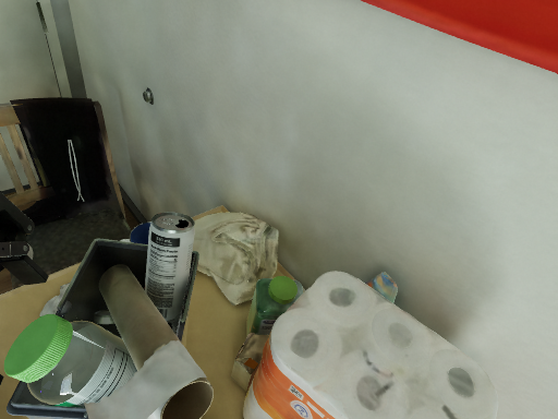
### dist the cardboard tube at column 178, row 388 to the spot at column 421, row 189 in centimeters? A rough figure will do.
The straight-line distance between the cardboard tube at column 178, row 388 and the spot at column 421, row 189 is 49 cm.

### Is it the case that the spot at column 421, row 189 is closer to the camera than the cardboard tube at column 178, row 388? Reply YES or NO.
NO

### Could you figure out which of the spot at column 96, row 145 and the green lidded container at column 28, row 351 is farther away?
From the camera's viewpoint, the farther of the spot at column 96, row 145 and the green lidded container at column 28, row 351 is the spot at column 96, row 145.

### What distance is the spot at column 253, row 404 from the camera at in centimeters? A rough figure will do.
The distance from the camera to the spot at column 253, row 404 is 59 cm.

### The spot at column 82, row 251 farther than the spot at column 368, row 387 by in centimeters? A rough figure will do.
Compared with the spot at column 368, row 387, the spot at column 82, row 251 is farther from the lens by 76 cm.

